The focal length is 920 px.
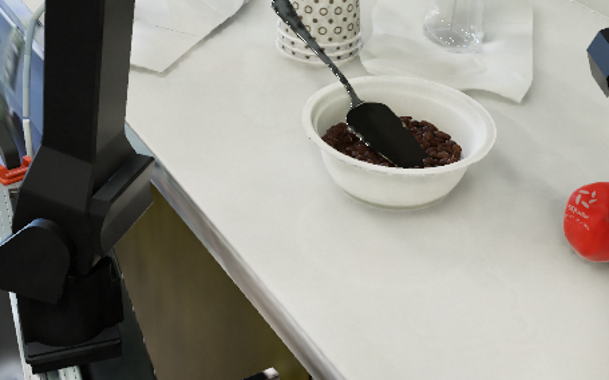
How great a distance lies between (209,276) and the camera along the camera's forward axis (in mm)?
779

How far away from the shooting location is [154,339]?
0.98 meters

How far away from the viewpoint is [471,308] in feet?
2.08

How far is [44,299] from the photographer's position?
58.9 cm

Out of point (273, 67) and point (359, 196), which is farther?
point (273, 67)

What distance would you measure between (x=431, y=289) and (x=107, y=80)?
10.68 inches

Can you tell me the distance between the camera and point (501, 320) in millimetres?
624

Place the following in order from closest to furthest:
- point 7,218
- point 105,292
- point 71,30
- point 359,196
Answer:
point 71,30
point 105,292
point 359,196
point 7,218

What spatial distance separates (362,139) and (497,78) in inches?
8.55

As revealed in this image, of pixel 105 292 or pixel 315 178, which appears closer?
pixel 105 292

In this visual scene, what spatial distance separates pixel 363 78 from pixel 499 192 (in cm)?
15.2

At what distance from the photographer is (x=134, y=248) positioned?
95.4 cm

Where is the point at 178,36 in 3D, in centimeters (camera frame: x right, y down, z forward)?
(-13.0, -15.9, 96.3)

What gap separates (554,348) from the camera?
1.977 ft

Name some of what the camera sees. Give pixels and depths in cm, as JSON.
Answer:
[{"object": "serving utensil", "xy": [386, 139], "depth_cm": 76.1}, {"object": "white bowl", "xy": [319, 110], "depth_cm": 75.3}, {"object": "white paper", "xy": [157, 51], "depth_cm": 93.0}]

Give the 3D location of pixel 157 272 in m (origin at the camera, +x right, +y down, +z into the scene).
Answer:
(-0.144, 0.081, 0.907)

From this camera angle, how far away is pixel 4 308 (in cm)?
75.5

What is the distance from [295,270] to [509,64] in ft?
1.30
